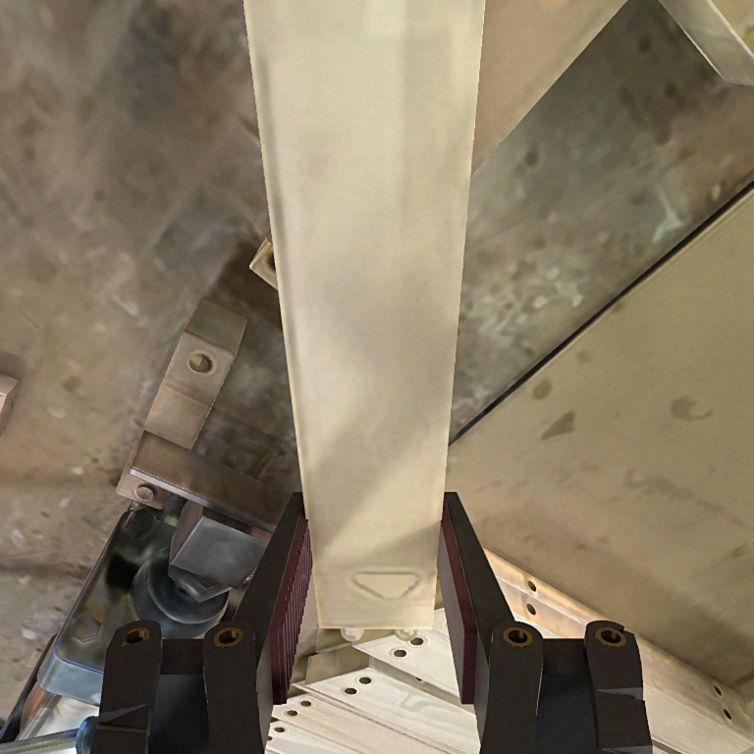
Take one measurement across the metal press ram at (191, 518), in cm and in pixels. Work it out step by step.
Physical size ≈ 6.5 cm
Edge pixels: (167, 573), (217, 462)
Apparent size = √((217 − 167)² + (573 − 462)²) = 122 px
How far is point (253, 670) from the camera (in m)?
0.11
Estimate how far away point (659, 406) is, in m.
0.30
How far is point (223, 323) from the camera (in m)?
0.27
